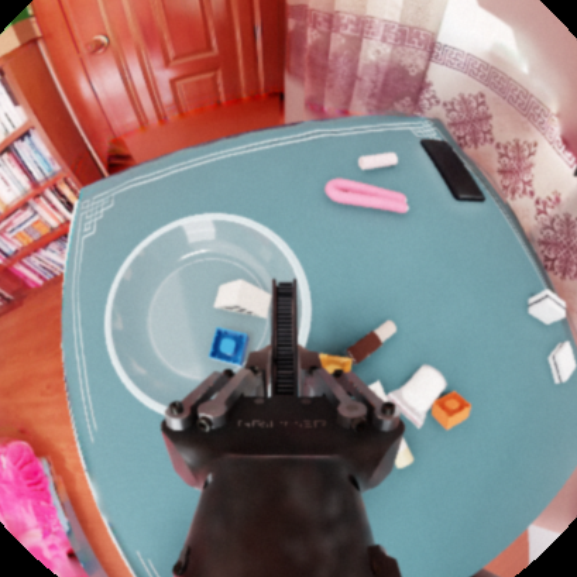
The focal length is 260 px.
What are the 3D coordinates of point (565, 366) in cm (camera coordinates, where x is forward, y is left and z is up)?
(22.5, -43.1, -12.8)

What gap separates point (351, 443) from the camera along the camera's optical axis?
0.076 m

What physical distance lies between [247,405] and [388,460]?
6.0 cm

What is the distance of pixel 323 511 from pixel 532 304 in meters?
0.445

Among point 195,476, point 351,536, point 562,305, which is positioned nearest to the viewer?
point 351,536

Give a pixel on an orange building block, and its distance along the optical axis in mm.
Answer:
(447, 409), 220 mm

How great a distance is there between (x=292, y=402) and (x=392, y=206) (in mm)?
315

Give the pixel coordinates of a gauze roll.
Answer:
(432, 383)

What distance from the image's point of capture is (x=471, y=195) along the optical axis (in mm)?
356

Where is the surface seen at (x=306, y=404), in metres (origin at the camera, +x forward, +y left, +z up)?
(0.102, -0.008, -0.049)

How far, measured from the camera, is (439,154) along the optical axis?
0.394 m

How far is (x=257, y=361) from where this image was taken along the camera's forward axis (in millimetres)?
148

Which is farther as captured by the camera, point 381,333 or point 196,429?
point 381,333

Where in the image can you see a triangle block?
[248,304]

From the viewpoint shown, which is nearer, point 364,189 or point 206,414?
point 206,414

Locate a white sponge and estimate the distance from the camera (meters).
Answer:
(548, 306), 0.247 meters

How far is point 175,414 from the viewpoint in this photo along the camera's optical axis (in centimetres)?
8.0

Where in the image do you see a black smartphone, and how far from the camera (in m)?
(442, 155), 0.393 m

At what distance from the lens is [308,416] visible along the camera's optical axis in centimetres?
9.3

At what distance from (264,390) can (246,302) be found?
0.438 feet

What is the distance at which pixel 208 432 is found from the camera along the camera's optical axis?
8.1cm

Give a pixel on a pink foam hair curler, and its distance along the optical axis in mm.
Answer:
[381, 199], 330 mm

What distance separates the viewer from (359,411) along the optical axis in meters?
0.085
